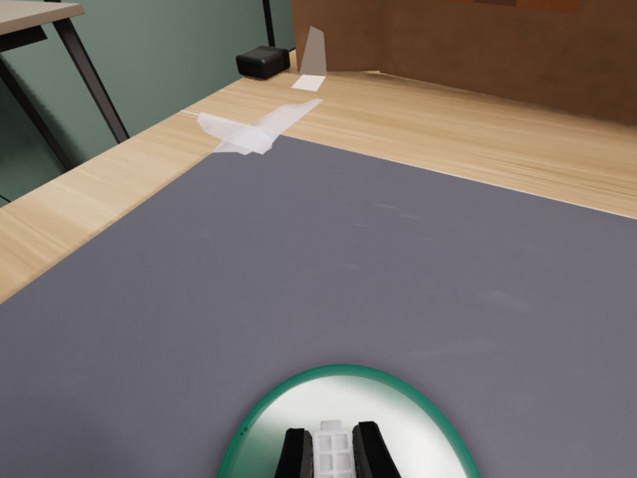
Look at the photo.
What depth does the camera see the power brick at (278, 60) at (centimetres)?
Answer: 38.4 centimetres.
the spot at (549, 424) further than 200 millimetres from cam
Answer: No.
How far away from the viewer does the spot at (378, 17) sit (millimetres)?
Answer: 336 millimetres.
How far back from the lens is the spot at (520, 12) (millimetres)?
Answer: 266 millimetres.
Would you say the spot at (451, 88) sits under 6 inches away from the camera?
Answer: No.
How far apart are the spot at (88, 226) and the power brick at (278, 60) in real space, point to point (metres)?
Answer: 0.284 metres.
